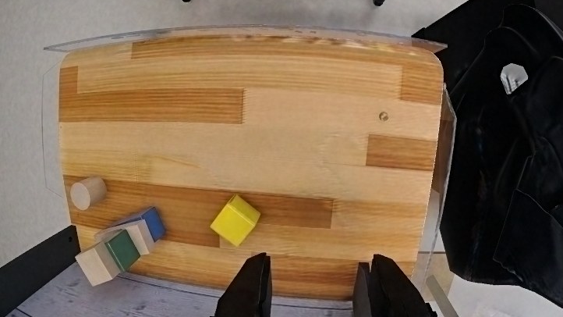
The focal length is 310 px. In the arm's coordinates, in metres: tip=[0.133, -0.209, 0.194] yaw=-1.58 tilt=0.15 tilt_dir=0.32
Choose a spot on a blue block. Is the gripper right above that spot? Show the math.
Blue block: pixel (150, 221)
Spot straight below the gripper: (319, 201)
Gap right in the image ~ -0.159 m
Gap up in the image ~ -0.017 m
Image right, in the arm's axes = (cos(yaw), sin(yaw)) = (cos(-1.58), sin(-1.58)) = (-0.009, -1.000)
Image up, in the arm's axes = (-sin(yaw), cos(yaw)) = (1.000, -0.009)
Move = gap right * image right + gap up * image up = -0.159 * (-0.009, -1.000) + (-0.017) * (1.000, -0.009) = (-0.016, 0.159) m
New position = tip + move = (0.133, -0.209) + (-0.016, 0.159) = (0.117, -0.050) m
Length of the move = sqrt((-0.016)**2 + 0.159**2) = 0.160 m
Lined up (within 0.02 m)? 0.160 >= 0.02, so no
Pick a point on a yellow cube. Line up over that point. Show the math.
Yellow cube: pixel (235, 228)
Spot straight below the gripper: (319, 201)
Gap right in the image ~ -0.071 m
Gap up in the image ~ -0.016 m
Image right, in the arm's axes = (cos(yaw), sin(yaw)) = (cos(-1.58), sin(-1.58)) = (-0.009, -1.000)
Image up, in the arm's axes = (-sin(yaw), cos(yaw)) = (1.000, -0.009)
Move = gap right * image right + gap up * image up = -0.071 * (-0.009, -1.000) + (-0.016) * (1.000, -0.009) = (-0.015, 0.071) m
New position = tip + move = (0.133, -0.209) + (-0.015, 0.071) = (0.118, -0.138) m
Length of the move = sqrt((-0.015)**2 + 0.071**2) = 0.073 m
Lined up before moving (within 0.02 m)? 0.073 >= 0.02, so no
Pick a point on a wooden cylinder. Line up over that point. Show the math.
Wooden cylinder: pixel (80, 191)
Spot straight below the gripper: (319, 201)
Gap right in the image ~ -0.236 m
Gap up in the image ~ 0.013 m
Image right, in the arm's axes = (cos(yaw), sin(yaw)) = (cos(-1.58), sin(-1.58)) = (-0.009, -1.000)
Image up, in the arm's axes = (-sin(yaw), cos(yaw)) = (1.000, -0.009)
Move = gap right * image right + gap up * image up = -0.236 * (-0.009, -1.000) + 0.013 * (1.000, -0.009) = (0.015, 0.236) m
New position = tip + move = (0.133, -0.209) + (0.015, 0.236) = (0.148, 0.027) m
Length of the move = sqrt(0.015**2 + 0.236**2) = 0.236 m
Lined up before moving (within 0.02 m)? 0.236 >= 0.02, so no
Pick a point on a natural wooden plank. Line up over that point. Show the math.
Natural wooden plank: pixel (139, 230)
Spot straight below the gripper: (319, 201)
Gap right in the image ~ -0.158 m
Gap up in the image ~ -0.017 m
Image right, in the arm's axes = (cos(yaw), sin(yaw)) = (cos(-1.58), sin(-1.58)) = (-0.009, -1.000)
Image up, in the arm's axes = (-sin(yaw), cos(yaw)) = (1.000, -0.009)
Move = gap right * image right + gap up * image up = -0.158 * (-0.009, -1.000) + (-0.017) * (1.000, -0.009) = (-0.016, 0.158) m
New position = tip + move = (0.133, -0.209) + (-0.016, 0.158) = (0.117, -0.051) m
Length of the move = sqrt((-0.016)**2 + 0.158**2) = 0.159 m
Lined up before moving (within 0.02 m)? 0.159 >= 0.02, so no
